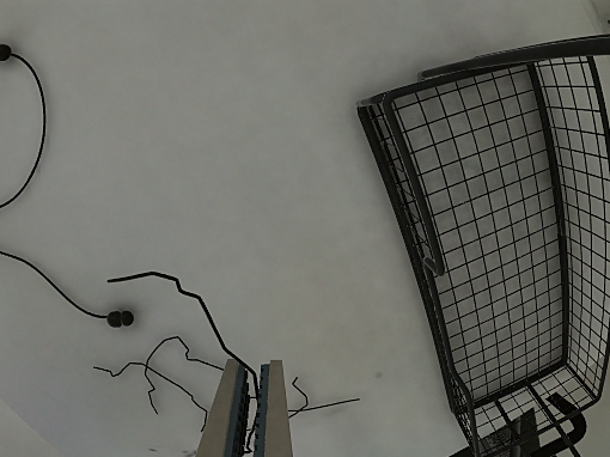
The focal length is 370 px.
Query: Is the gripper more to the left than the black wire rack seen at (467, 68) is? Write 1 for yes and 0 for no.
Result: 1
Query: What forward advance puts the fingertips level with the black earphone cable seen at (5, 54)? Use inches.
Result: 3.5 in
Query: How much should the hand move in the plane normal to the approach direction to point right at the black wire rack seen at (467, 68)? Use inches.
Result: right: 3.2 in and up: 4.5 in
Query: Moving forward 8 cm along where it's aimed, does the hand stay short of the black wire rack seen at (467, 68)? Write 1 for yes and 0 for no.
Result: 0
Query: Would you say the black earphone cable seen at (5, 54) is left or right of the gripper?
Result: left
